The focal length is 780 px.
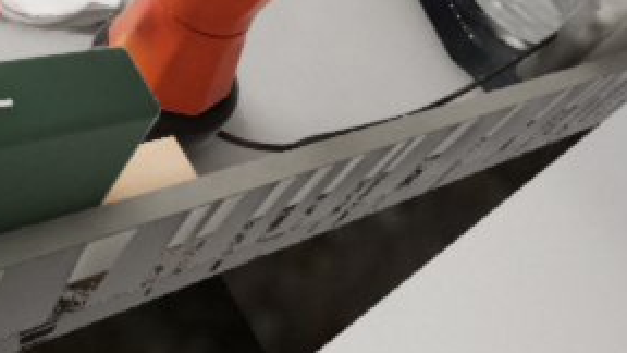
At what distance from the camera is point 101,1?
64.9 centimetres

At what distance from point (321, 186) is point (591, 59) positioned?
1.288ft

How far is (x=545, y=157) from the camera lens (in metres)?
1.106

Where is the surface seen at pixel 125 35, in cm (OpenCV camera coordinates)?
(-13.6, -10.1, 54.3)

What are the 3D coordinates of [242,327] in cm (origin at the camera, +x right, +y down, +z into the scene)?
(-15.3, 31.7, 166.5)

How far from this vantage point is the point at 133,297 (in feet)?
1.773

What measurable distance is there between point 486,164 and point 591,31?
166 mm

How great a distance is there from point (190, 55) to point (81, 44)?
0.144m

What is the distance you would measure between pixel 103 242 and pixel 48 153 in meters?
0.139

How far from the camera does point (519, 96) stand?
0.700m

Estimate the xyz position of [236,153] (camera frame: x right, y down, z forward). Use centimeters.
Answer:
(-6.5, -1.9, 64.1)

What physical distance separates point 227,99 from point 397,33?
0.317 m

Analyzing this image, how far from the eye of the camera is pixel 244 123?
2.187ft

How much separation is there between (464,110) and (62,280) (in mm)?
359

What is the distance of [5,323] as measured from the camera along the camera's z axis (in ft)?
1.442

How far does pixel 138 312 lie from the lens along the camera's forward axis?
1557 millimetres

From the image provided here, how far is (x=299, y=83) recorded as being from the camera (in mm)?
732

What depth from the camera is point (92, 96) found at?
1.163 feet
